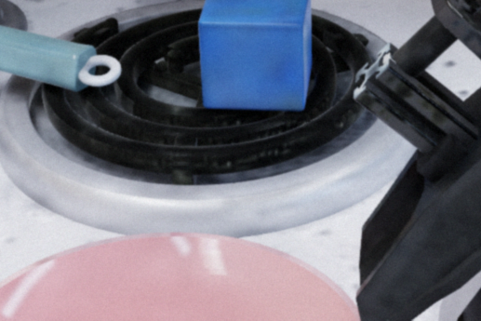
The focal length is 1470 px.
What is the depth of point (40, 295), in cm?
35.4
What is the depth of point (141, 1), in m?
0.549
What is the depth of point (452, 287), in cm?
28.9
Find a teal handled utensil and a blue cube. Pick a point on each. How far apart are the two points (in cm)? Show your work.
Teal handled utensil: pixel (10, 45), depth ≈ 45.1 cm
Blue cube: pixel (252, 53), depth ≈ 42.8 cm
Difference across the image ≈ 7.4 cm
Depth difference = 45.1 - 42.8 = 2.3 cm
Straight-line distance = sqrt(difference across the image^2 + depth difference^2) = sqrt(7.4^2 + 2.3^2) = 7.7 cm
